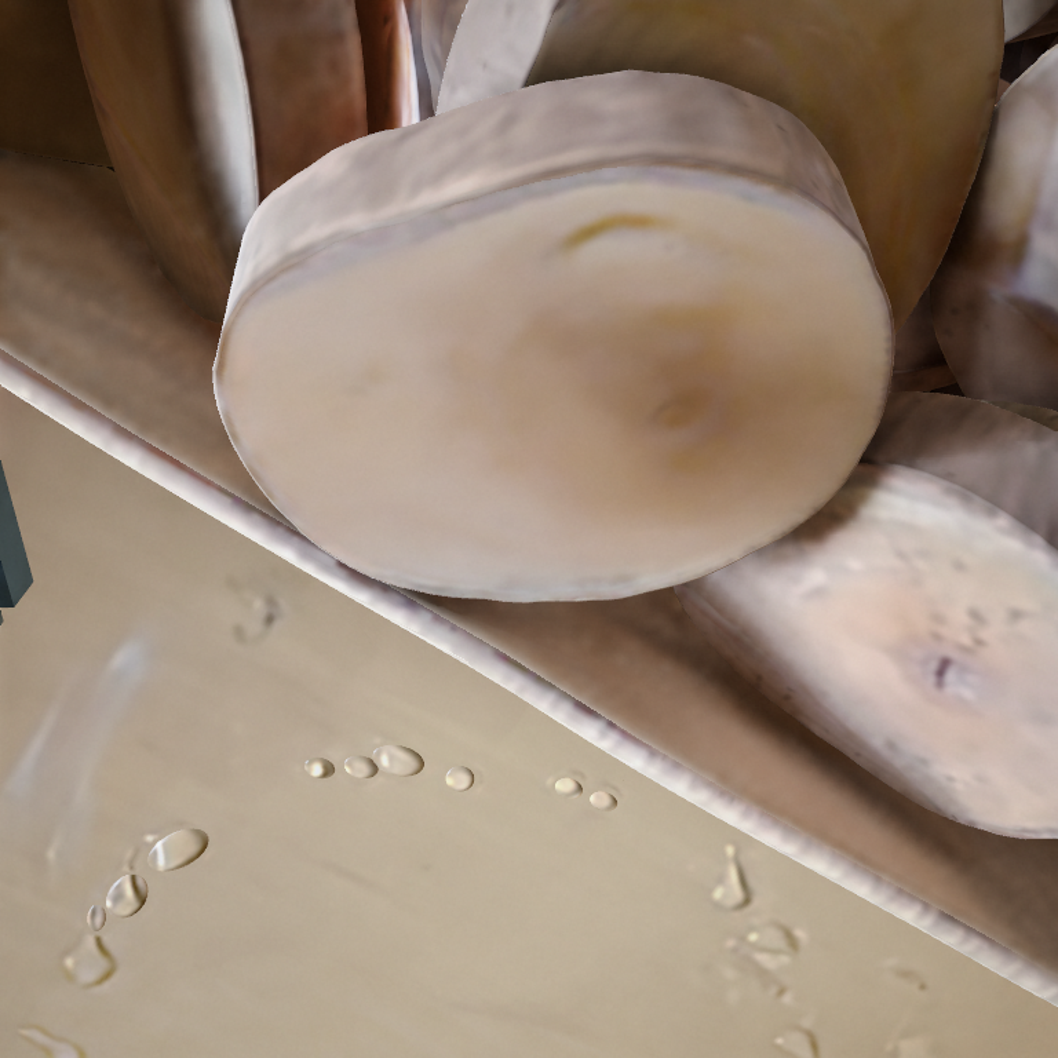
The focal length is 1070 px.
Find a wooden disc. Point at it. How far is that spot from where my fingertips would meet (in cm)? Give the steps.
Where the fingertips would meet: at (544, 433), depth ≈ 8.3 cm
Wooden disc: at (513, 338), depth ≈ 10.6 cm
Ahead = object depth - fingertip depth = 10.6 - 8.3 = 2.3 cm
Right of the fingertips ≈ -0.3 cm
Down from the fingertips ≈ -1.2 cm
Straight-line distance = √(ahead² + right² + down²) = √(2.3² + (-0.3)² + (-1.2)²) = 2.6 cm
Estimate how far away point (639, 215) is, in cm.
9.8
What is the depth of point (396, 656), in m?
0.216
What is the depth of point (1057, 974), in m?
0.149
